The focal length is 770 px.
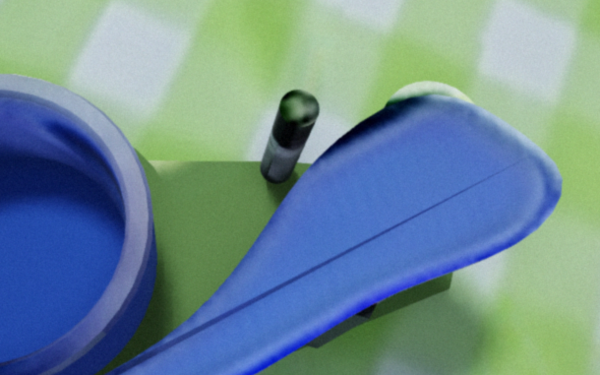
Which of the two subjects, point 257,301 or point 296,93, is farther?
point 296,93

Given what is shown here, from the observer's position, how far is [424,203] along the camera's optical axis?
0.159 m

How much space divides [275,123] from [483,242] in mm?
59

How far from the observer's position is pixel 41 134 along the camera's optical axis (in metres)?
0.194

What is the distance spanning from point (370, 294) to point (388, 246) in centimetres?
1.1

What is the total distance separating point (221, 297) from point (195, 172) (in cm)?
7.8

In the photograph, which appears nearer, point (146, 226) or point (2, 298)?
point (146, 226)

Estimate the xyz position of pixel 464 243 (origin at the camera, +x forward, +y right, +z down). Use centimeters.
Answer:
(15.8, 3.3, 1.1)

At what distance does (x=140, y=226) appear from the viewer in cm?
16.9

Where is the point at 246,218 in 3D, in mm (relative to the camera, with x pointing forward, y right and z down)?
(218, -15, 9)

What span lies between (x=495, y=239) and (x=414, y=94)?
0.118 ft

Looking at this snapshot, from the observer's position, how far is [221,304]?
14.6 cm

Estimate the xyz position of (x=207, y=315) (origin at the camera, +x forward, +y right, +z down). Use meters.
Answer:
(0.145, -0.018, 0.024)

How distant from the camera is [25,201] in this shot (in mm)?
207

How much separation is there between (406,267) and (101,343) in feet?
0.224

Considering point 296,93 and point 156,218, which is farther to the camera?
point 156,218

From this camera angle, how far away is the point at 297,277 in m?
0.151

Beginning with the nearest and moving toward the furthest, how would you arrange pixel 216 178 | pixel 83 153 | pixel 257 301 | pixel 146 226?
1. pixel 257 301
2. pixel 146 226
3. pixel 83 153
4. pixel 216 178

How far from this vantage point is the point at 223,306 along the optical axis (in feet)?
0.480

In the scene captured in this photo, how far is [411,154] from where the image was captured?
162mm

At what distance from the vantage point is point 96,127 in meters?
0.174

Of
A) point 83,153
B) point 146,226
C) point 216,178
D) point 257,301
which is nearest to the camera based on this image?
point 257,301
